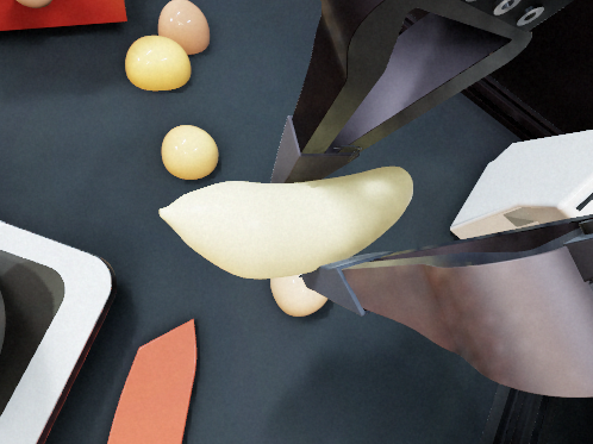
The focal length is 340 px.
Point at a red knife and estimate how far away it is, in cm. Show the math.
Location: (132, 441)
Edges: (110, 431), (182, 443)
Apparent size = √((182 − 110)² + (443 − 431)²) = 73 px
Physical size ≈ 4.0 cm
Depth = focal length × physical size / apparent size = 340 × 4.0 / 73 = 18.6 cm
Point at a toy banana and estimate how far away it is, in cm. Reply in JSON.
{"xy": [248, 218], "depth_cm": 8.6}
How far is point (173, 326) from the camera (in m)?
0.218
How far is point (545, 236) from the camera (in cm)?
7.7
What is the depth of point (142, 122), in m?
0.258
